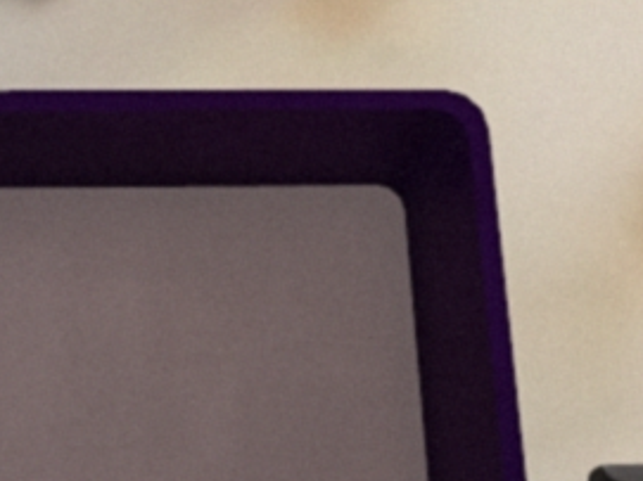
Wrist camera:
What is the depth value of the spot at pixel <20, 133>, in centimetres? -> 13.6 cm or so.
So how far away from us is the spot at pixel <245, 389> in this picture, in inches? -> That's 5.9 in.
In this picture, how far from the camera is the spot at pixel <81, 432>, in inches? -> It's 5.7 in away.
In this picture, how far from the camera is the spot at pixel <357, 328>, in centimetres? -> About 15.3 cm from the camera.
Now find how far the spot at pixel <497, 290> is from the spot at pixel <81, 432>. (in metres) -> Close to 0.044 m.
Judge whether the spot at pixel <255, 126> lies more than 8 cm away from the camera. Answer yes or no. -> yes
